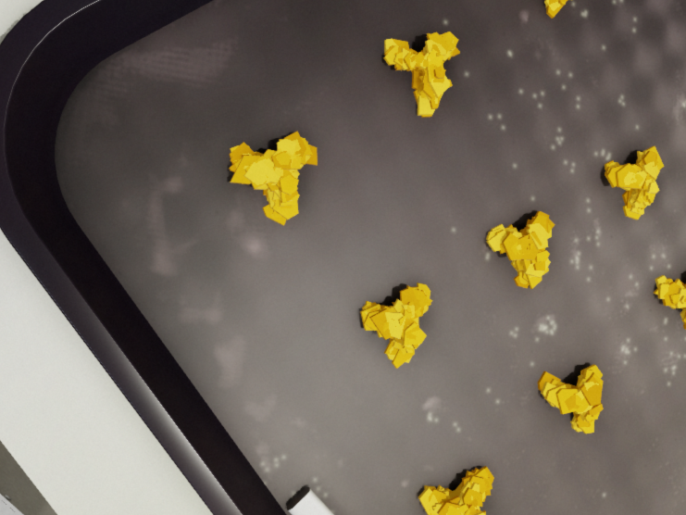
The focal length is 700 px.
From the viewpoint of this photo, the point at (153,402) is 200 mm away.
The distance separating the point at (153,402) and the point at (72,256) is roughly 47 mm.
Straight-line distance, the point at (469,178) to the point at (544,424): 95 mm.
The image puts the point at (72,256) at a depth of 202 mm.
